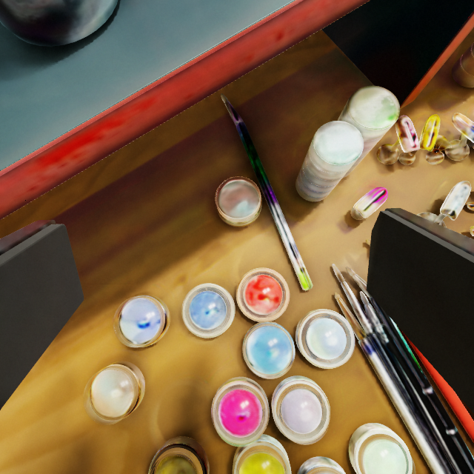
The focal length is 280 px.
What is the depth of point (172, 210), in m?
0.238
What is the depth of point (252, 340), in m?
0.197
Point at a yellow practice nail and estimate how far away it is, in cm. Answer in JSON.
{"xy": [426, 143], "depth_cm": 21.6}
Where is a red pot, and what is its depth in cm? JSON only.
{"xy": [256, 298], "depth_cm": 20.1}
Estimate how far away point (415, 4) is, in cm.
18.7
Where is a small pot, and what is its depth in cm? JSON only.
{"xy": [229, 198], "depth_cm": 21.9}
